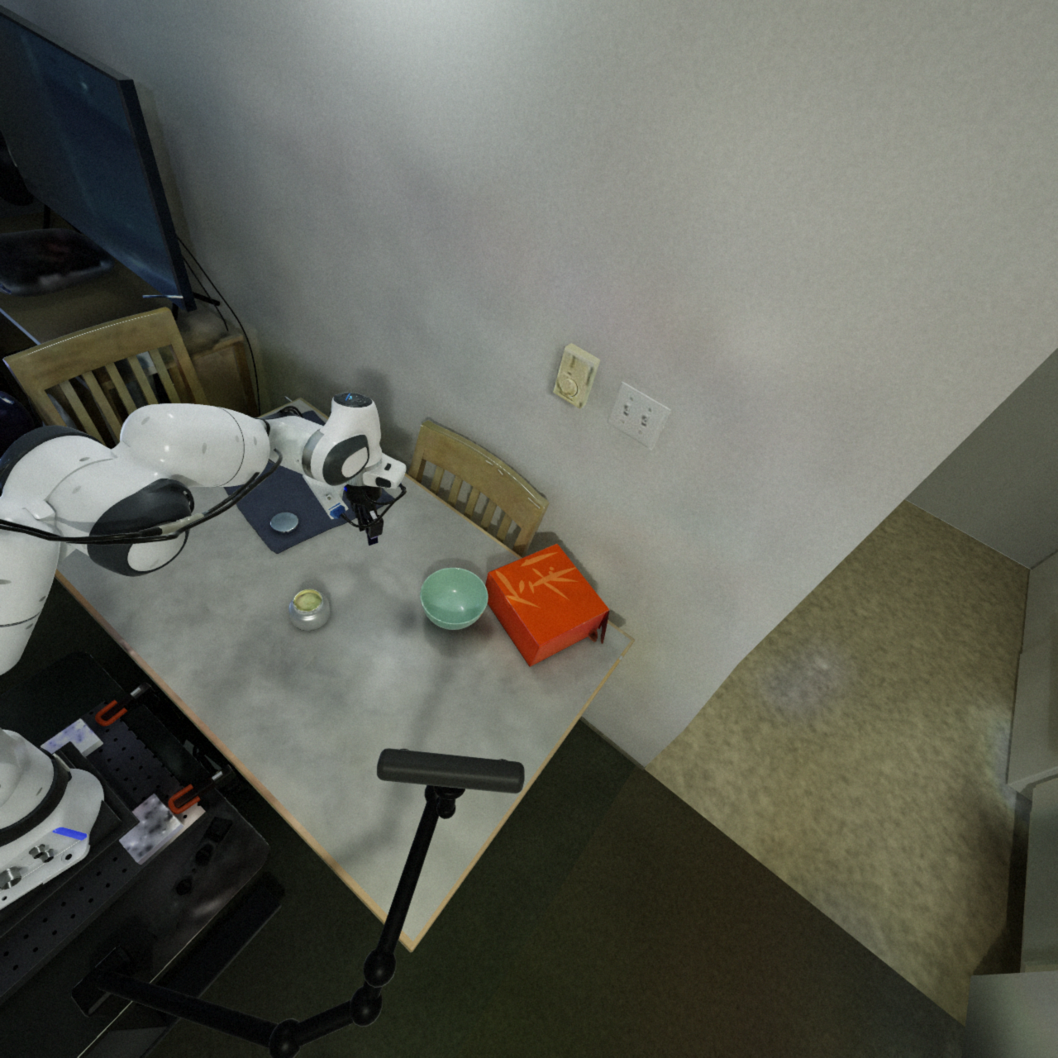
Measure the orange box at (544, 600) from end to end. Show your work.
True span ≈ 23.3 cm
Edge pixels: (517, 560), (573, 644)
Span in the image = sqrt((573 - 517)^2 + (644 - 560)^2) = 101 px
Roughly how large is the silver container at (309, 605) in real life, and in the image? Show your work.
True span ≈ 9.0 cm
Edge pixels: (309, 588), (309, 630)
Span in the image = 630 - 588 = 42 px
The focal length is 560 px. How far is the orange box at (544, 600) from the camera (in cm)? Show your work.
Distance from the camera = focal length * true span / span in the image = 560 * 23.3 / 101 = 129.2 cm
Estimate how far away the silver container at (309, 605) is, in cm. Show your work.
Distance from the camera = focal length * true span / span in the image = 560 * 9.0 / 42 = 120.0 cm
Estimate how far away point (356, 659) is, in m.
1.18
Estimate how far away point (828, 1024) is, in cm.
154.4
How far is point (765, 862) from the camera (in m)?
1.79
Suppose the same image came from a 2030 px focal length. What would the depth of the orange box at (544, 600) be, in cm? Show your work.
Distance from the camera = focal length * true span / span in the image = 2030 * 23.3 / 101 = 468.3 cm
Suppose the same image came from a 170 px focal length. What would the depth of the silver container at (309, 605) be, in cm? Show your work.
Distance from the camera = focal length * true span / span in the image = 170 * 9.0 / 42 = 36.4 cm
